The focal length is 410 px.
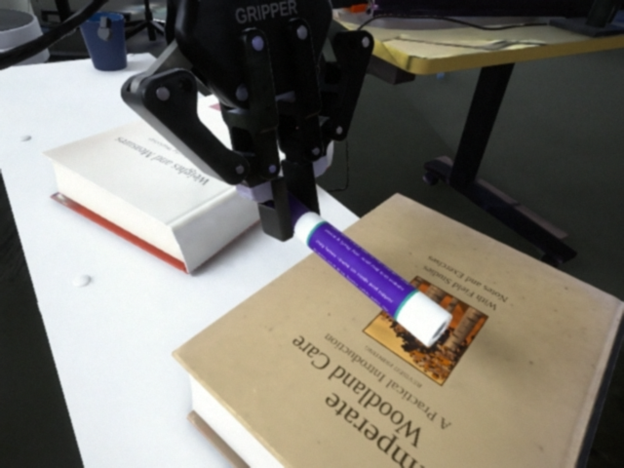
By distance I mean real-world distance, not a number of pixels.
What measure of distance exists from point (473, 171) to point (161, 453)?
1.471m

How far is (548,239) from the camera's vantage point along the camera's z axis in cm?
130.3

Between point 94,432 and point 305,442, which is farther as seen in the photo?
point 94,432

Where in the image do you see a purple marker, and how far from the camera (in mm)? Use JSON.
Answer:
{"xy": [348, 264], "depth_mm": 206}

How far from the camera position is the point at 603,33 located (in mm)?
631

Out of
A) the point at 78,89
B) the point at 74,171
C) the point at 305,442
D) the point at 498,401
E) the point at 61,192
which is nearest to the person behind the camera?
the point at 305,442

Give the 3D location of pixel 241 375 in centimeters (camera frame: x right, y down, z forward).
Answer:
(-3.8, 7.5, 22.0)

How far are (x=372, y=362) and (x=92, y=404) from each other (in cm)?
17.9

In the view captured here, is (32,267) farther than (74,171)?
No

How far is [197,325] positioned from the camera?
1.036 ft

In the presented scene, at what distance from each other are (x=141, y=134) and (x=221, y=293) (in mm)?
231

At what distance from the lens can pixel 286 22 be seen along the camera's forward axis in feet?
0.619

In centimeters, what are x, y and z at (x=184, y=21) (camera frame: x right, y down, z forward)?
(-5.0, -8.3, 16.2)

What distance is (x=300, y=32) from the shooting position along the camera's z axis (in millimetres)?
187

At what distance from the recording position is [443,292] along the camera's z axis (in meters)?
0.283

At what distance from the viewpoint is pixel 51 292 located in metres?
0.331

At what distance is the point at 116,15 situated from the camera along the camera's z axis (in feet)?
2.403

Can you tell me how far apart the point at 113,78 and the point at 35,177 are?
1.085 ft
